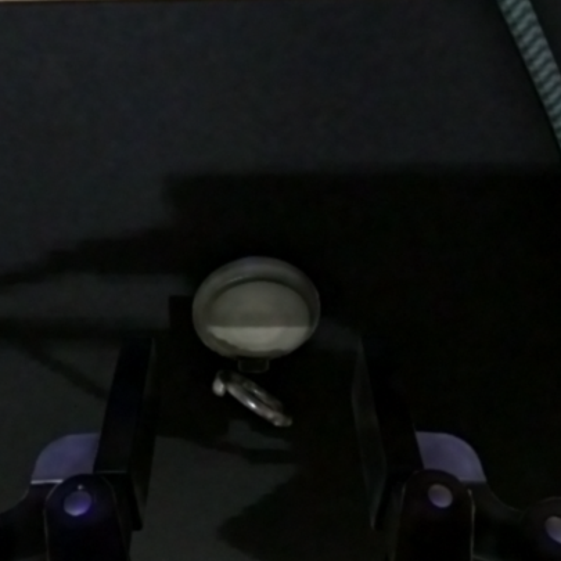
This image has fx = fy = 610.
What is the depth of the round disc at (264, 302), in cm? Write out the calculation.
Physical size ≈ 3.3 cm
Edge pixels: (206, 344), (305, 274)
Size in the image = √((305 − 206)² + (344 − 274)²) = 121 px
Distance = focal length × physical size / size in the image = 610 × 3.3 / 121 = 16.6 cm
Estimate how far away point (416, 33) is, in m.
0.12
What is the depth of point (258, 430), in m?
0.20
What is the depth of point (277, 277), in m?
0.15
